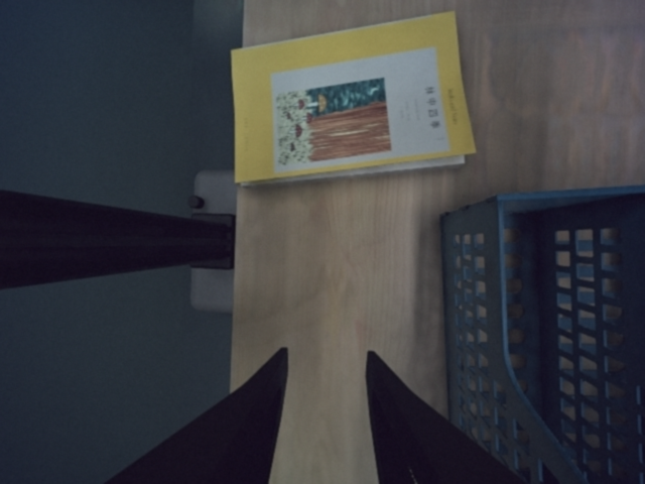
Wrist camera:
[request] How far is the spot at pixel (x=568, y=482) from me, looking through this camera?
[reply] 10.2 centimetres
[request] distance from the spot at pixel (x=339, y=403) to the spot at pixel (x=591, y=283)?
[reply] 24.0 centimetres
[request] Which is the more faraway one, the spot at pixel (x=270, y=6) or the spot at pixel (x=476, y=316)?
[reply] the spot at pixel (x=270, y=6)
